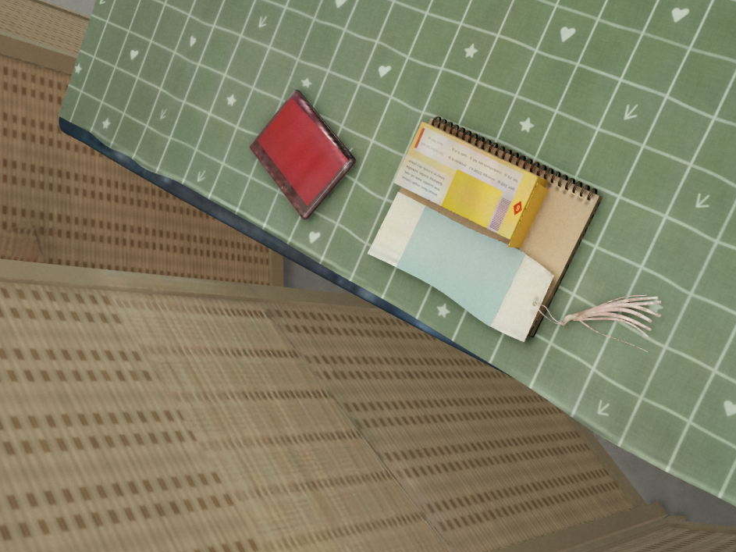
the spot at (336, 10) distance from viewpoint ... 1.1 metres
the spot at (12, 51) distance from viewpoint ... 1.5 metres
the yellow box located at (467, 188) distance from viewpoint ... 1.0 metres
the spot at (621, 528) distance from viewpoint ... 1.5 metres
the spot at (478, 368) distance from viewpoint ... 1.5 metres
the spot at (708, 271) distance from viewpoint ... 0.9 metres
the spot at (107, 222) depth beyond the spot at (344, 239) ... 0.6 metres
